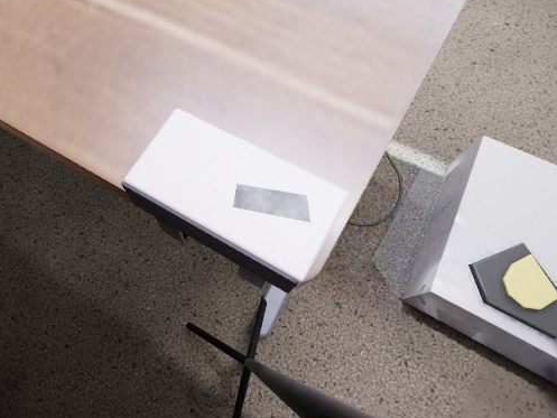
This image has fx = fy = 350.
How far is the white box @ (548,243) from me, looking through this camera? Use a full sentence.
The depth at the white box @ (548,243) is 1.141m.
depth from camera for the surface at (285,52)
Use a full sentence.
The surface at (285,52) has a depth from the camera of 0.348m.
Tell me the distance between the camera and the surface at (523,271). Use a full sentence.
From the lens, the surface at (523,271) is about 1.063m away.
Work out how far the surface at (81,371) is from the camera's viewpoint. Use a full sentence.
The estimated depth of the surface at (81,371) from the camera is 0.927m.
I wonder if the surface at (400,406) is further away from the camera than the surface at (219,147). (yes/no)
yes
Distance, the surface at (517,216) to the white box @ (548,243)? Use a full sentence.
Between the surface at (517,216) and the white box @ (548,243), the distance is 0.098m.
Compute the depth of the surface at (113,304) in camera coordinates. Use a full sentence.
From where the picture was taken, the surface at (113,304) is about 1.020m away.
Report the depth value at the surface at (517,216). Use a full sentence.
The estimated depth of the surface at (517,216) from the camera is 1.160m.
